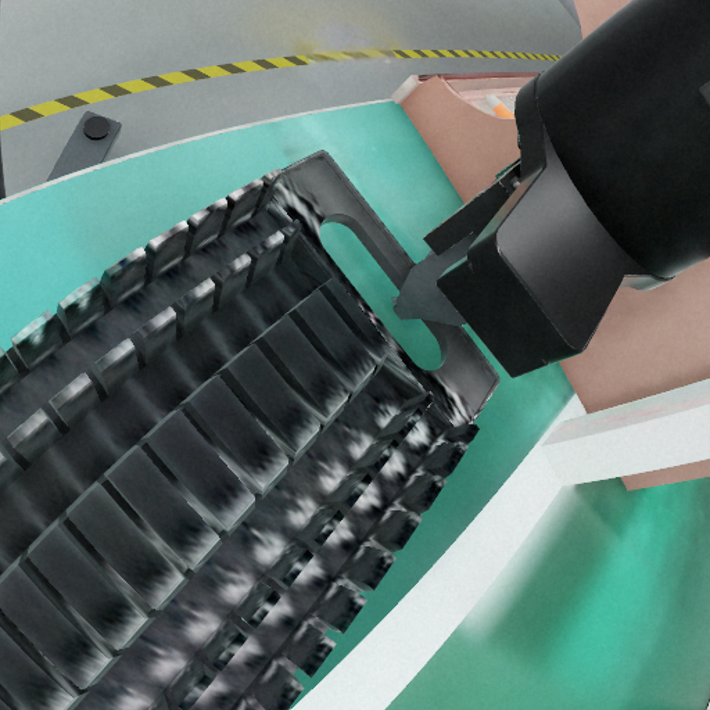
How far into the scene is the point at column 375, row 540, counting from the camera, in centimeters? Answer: 14.7 cm
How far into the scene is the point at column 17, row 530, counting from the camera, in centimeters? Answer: 10.9 cm
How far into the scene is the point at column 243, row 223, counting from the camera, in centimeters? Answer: 16.4 cm
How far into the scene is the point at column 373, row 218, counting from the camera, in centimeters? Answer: 18.7 cm
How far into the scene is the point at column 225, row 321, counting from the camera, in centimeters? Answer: 15.8 cm
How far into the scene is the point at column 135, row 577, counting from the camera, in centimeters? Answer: 11.0 cm
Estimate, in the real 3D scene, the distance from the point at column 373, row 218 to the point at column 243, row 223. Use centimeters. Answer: 5.1 cm
